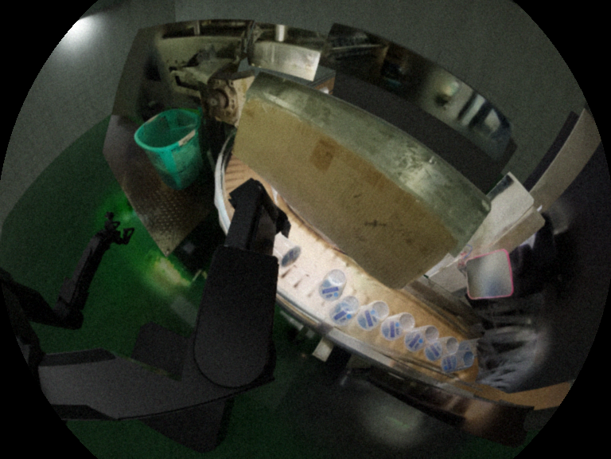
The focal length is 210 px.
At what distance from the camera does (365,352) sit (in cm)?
42.8

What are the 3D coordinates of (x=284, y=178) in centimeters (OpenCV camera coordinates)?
(-4.9, -11.6, 48.0)

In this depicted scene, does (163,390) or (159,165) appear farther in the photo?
(159,165)

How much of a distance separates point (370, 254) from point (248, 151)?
406 mm

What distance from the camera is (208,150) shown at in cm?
116.8

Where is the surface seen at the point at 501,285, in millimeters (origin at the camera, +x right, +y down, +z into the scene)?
(382, 109, 280)

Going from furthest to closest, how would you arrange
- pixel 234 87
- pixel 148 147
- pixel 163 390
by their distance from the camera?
pixel 148 147
pixel 234 87
pixel 163 390

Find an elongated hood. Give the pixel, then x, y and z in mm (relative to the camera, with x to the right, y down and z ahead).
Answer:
(376, 144), at (132, -158, 360)

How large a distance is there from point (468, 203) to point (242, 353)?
387 mm

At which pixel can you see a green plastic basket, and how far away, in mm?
(182, 158), 909 mm

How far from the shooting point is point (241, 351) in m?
0.18

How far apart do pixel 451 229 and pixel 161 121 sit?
1572mm

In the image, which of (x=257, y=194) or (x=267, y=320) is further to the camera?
(x=257, y=194)

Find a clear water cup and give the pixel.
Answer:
[399, 327]

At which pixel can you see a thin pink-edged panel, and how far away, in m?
(488, 280), 0.319 m

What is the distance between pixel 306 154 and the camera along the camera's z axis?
427 millimetres

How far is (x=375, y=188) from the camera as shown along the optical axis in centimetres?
36.5

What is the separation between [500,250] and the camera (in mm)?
288

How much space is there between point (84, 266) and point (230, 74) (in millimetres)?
873

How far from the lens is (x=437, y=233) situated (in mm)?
312

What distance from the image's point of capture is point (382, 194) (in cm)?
36.0
